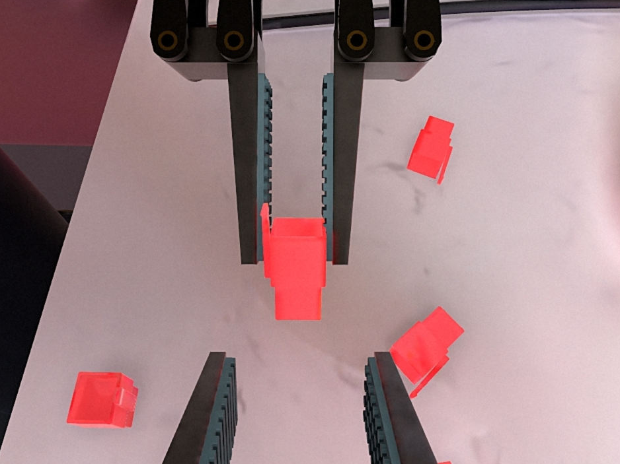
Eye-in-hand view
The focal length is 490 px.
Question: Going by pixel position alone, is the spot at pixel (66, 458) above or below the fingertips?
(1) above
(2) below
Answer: 2

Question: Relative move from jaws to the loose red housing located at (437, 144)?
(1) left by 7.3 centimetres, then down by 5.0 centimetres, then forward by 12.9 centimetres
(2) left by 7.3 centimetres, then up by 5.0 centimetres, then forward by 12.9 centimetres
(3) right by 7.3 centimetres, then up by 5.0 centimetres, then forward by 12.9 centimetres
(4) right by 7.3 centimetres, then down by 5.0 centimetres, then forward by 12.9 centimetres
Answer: 3

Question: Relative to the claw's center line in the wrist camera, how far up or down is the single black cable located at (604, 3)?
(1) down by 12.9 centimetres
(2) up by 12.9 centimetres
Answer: 2

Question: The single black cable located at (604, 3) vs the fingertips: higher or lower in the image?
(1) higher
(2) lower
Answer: 1

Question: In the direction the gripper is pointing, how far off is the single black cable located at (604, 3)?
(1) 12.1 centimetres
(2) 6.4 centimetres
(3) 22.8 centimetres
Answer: 3

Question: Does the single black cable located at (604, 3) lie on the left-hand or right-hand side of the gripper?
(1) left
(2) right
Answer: 2

